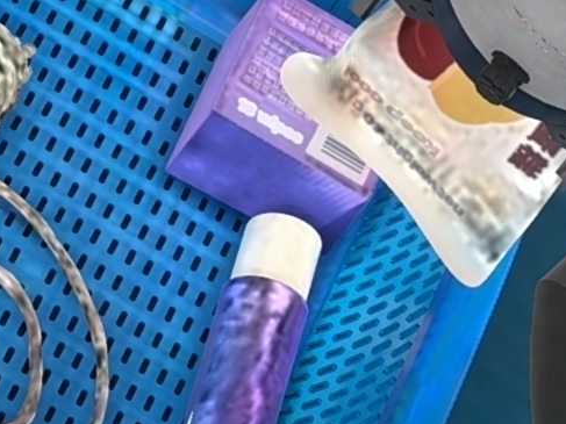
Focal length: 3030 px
pixel (508,360) z-depth: 115.1 centimetres.
distance from camera to the purple tube @ (252,315): 107.4 centimetres.
range to pixel (281,217): 110.0 centimetres.
pixel (193,365) range from camera: 109.7 centimetres.
far object pixel (441,358) vs pixel (546,85): Pixel (441,358).
which farther pixel (52,144) or pixel (391,24): Pixel (52,144).
pixel (508,360) to pixel (391,24) straight line: 26.9 centimetres.
